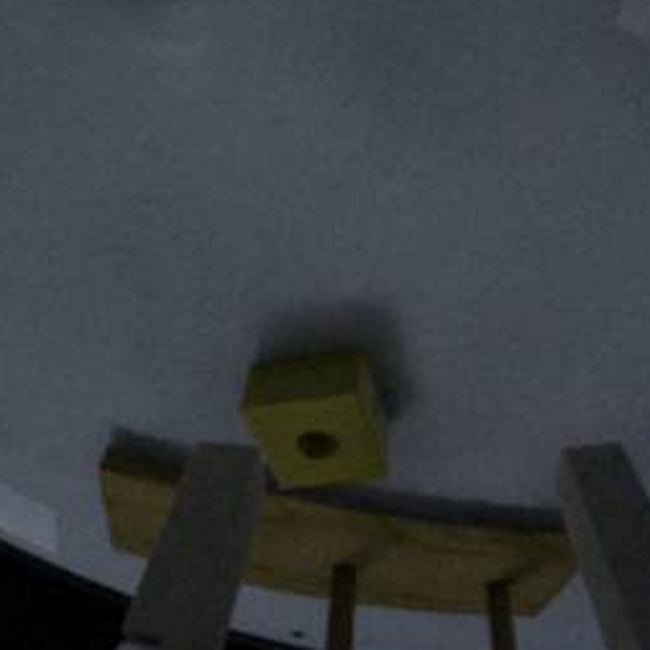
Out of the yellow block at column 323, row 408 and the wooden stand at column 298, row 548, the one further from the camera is the wooden stand.
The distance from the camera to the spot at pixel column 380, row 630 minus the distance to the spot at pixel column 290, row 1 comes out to 9 inches.
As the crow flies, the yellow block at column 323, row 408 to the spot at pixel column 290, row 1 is 6 inches.
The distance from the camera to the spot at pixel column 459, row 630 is 16 inches.
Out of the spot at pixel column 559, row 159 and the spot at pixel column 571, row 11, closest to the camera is the spot at pixel column 571, row 11.
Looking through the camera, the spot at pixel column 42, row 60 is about 7 inches away.
